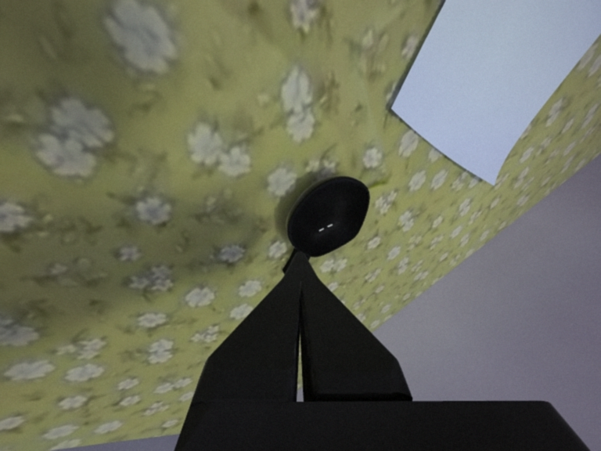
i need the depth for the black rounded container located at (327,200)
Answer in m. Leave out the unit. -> 0.158
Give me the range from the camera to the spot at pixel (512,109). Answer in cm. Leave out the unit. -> 19.4
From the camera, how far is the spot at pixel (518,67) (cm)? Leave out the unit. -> 16.8
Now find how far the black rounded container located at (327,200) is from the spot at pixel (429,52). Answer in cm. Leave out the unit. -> 11.9
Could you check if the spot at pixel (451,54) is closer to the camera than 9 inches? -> yes
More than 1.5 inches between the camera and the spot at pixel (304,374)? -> yes
